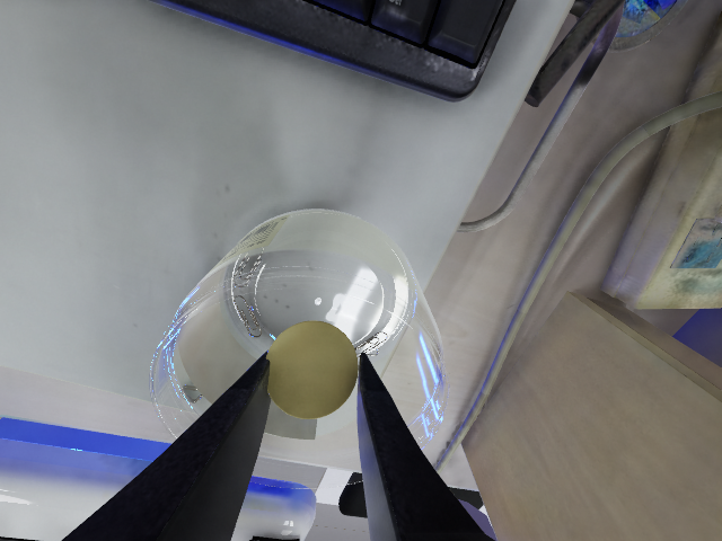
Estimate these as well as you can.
[request] How far into the scene is the pale yellow disc located at (x=310, y=347), counting from the camera in m?
[reply] 0.097 metres
[request] how far apart the pale yellow disc located at (x=310, y=347) and the spot at (x=590, y=361)
(in m)
[reply] 0.210 metres
[request] Is the spot at (x=133, y=306) farther from the camera than the spot at (x=470, y=349), or is it the other way around?
[reply] The spot at (x=470, y=349)
[request] Compute the depth of the spot at (x=142, y=486) in camera coordinates. (in m)
[reply] 0.055 metres
[request] How much more distant than the spot at (x=335, y=171) is the spot at (x=646, y=275) in m?
[reply] 0.068 metres
[request] quick check: the spot at (x=222, y=21) or the spot at (x=590, y=361) closer to cam?
[reply] The spot at (x=222, y=21)
[request] Estimate, in the real 3D scene, the distance from the spot at (x=470, y=349) to the spot at (x=222, y=21). (in m)
[reply] 0.266 metres
